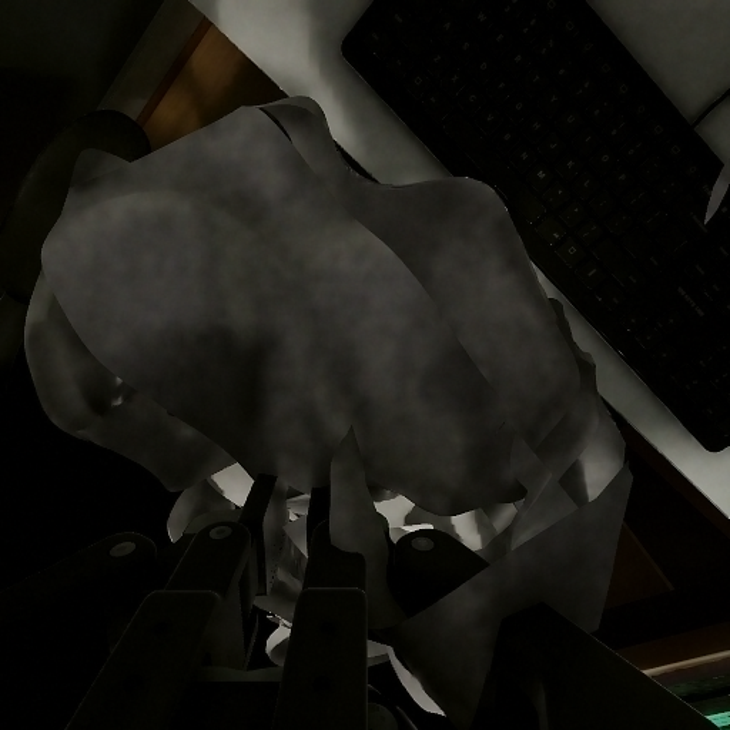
> Depth reading at the grey white towel located at 187,340?
A) 0.100 m
B) 0.190 m
A
> For this image, determine the depth of the surface at 116,17.
A) 0.861 m
B) 0.403 m
A
> Given 0.2 m, is the surface at 680,291 nearer the camera than that?
A) Yes
B) No
B
